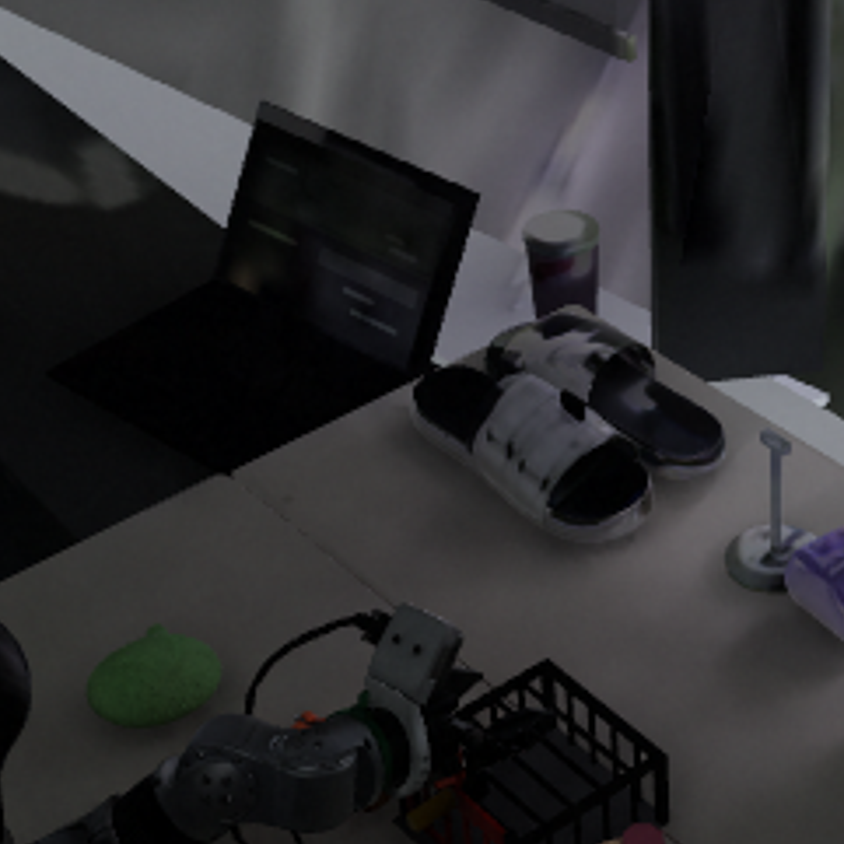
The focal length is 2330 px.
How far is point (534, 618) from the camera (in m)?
1.886
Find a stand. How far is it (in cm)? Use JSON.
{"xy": [747, 558], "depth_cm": 192.9}
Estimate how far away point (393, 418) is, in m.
2.123
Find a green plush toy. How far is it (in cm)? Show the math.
Location: (187, 677)
Edges: (99, 717), (208, 644)
Span in the image = sqrt((208 - 99)^2 + (717 - 644)^2) = 131 px
Physical span: about 9.8 cm
Distance = focal length * physical span / span in the image = 2330 * 9.8 / 131 = 174.3 cm
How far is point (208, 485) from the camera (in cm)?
204.8
